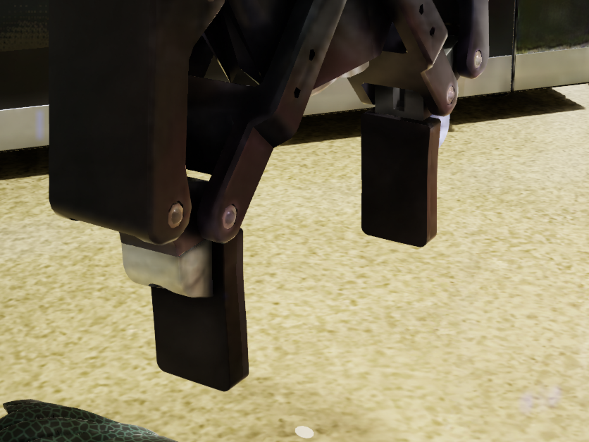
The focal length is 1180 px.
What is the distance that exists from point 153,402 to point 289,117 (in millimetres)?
286

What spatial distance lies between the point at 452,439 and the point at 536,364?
0.247 feet

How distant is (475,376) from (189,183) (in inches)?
12.26

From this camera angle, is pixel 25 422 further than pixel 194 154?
Yes

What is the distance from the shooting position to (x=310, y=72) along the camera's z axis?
0.833 feet

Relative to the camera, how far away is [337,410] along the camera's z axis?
0.502 m

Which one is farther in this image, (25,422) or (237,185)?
(25,422)

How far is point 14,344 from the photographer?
22.19 inches

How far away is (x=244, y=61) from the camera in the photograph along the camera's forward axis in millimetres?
261

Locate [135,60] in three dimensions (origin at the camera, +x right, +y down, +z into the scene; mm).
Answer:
(-29, -29, 218)

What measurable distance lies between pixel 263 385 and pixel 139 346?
7.1 cm

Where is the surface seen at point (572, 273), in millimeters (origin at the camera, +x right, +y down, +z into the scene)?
(147, 28, 624)

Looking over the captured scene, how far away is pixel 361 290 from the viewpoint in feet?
2.000

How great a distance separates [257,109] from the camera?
0.809 ft

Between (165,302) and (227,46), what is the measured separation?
59 mm

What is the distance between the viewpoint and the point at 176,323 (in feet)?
0.876

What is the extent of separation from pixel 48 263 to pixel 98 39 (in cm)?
44.2

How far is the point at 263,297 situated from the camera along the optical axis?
60.5cm

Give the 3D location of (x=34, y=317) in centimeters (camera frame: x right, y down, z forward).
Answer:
(-12.9, 4.8, 58.9)

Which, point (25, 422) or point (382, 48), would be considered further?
point (25, 422)

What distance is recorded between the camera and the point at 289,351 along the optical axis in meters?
0.551

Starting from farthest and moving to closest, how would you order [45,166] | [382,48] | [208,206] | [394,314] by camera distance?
[45,166] → [394,314] → [382,48] → [208,206]

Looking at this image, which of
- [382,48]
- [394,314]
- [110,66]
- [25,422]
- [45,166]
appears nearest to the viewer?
[110,66]
